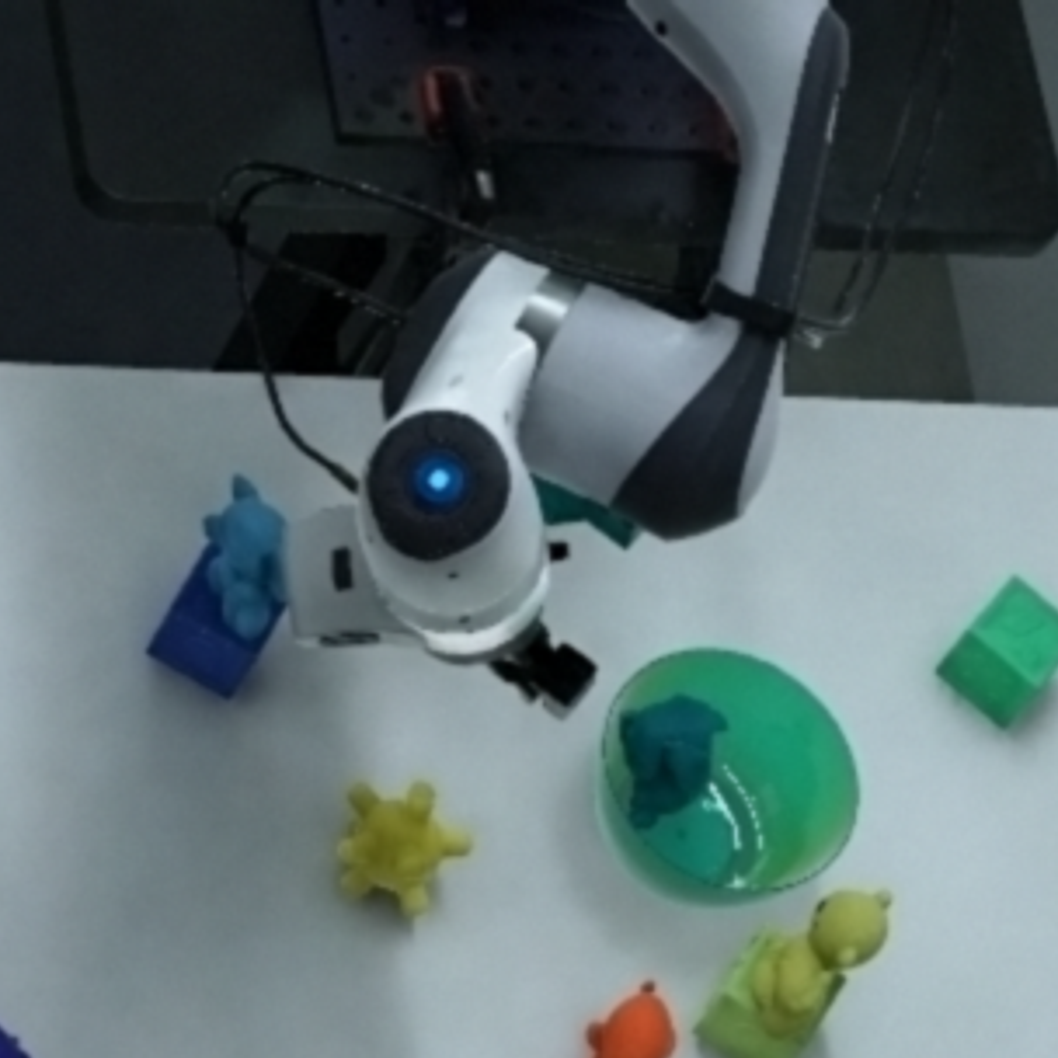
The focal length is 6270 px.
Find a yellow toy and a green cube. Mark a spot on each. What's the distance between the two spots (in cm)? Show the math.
Yellow toy: at (798, 958), depth: about 341.5 cm
Green cube: at (1017, 649), depth: about 360.8 cm
Difference in the image plane: about 21.5 cm
Depth difference = 360.8 - 341.5 = 19.3 cm
Straight-line distance = sqrt(difference in the image plane^2 + depth difference^2) = sqrt(21.5^2 + 19.3^2) = 28.9 cm
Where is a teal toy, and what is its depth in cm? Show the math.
Pixel: (666, 753)
Opposite edges: (670, 700), (680, 810)
Apparent size = sqrt((680 - 670)^2 + (810 - 700)^2) = 110 px
True size: about 6.2 cm
Distance = focal length * true size / apparent size = 6270 * 6.2 / 110 = 353.4 cm
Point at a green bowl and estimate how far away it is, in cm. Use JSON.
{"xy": [777, 791], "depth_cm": 353.9}
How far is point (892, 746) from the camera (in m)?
3.61
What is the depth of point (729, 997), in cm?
343.2
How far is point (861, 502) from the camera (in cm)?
368.1
